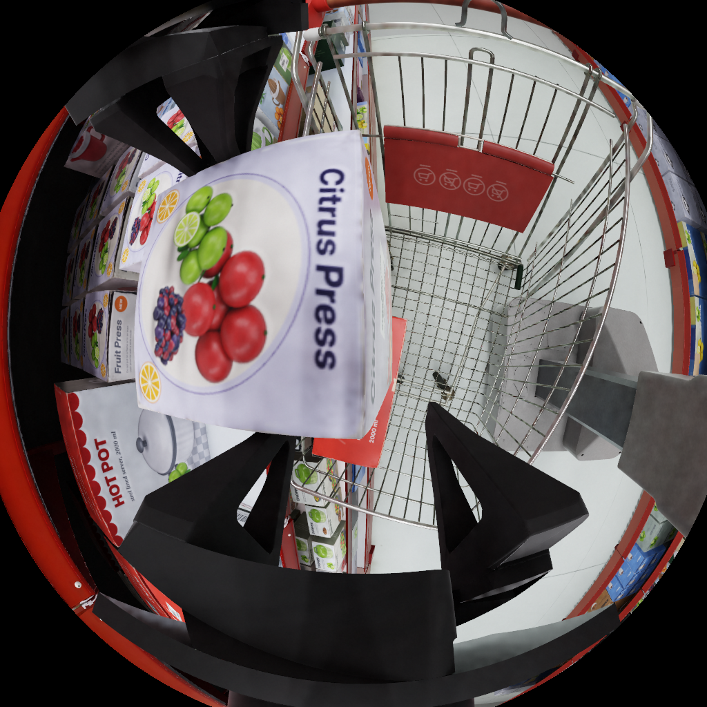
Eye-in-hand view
The camera sees the spot at (217, 420) at a depth of 3.3 inches.
A string stretched from the wire shopping cart at (512, 186) to the citrus press box at (295, 316) would measure 17.0 inches.
The distance separating the spot at (397, 181) and the spot at (217, 420) is roughly 18.2 inches.
From the lens, the citrus press box at (295, 316) is about 3.0 inches away.
